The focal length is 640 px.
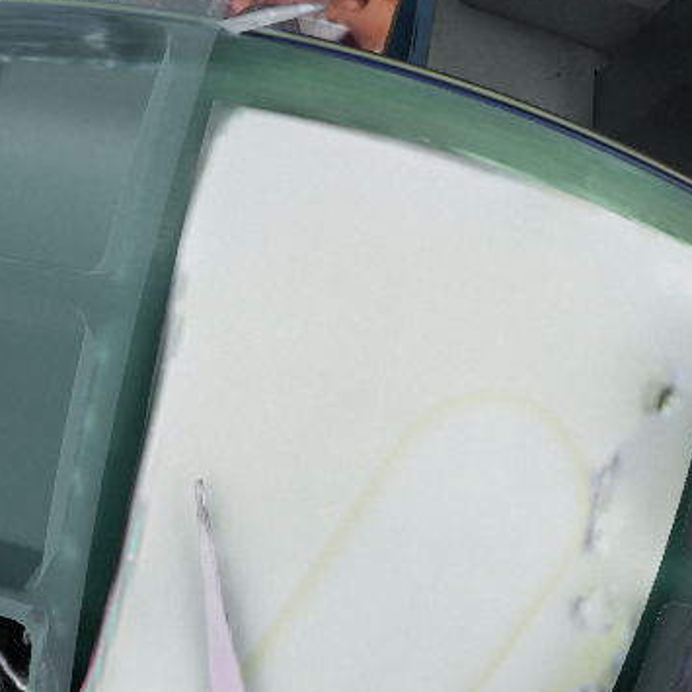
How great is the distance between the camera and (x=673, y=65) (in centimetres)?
47.4

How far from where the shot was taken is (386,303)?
0.445ft

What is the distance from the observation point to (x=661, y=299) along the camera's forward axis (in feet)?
0.468

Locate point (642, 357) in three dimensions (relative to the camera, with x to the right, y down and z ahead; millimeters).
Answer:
(70, 1, 141)

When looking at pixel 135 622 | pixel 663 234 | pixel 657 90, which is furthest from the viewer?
pixel 657 90

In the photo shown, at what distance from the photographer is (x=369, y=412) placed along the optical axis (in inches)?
5.24

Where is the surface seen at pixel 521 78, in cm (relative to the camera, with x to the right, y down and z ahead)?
(18.9, -29.0, 63.7)

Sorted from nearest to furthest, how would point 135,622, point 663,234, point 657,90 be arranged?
point 135,622, point 663,234, point 657,90

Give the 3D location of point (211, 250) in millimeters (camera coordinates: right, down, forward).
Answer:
(-28, -21, 133)

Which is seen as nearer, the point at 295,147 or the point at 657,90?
the point at 295,147

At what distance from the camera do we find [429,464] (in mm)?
133

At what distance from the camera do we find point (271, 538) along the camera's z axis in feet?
0.422

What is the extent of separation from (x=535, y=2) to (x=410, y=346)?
62.2cm

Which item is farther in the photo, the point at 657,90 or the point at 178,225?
the point at 657,90

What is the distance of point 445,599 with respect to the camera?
13.1 centimetres

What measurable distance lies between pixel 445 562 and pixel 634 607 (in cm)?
5.1

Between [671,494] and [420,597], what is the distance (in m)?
0.067

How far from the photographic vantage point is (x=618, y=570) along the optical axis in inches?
5.34

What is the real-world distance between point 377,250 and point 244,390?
41 mm

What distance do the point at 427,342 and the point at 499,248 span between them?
0.027 metres

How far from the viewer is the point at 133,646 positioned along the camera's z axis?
0.404 ft

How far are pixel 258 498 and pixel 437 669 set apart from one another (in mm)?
56
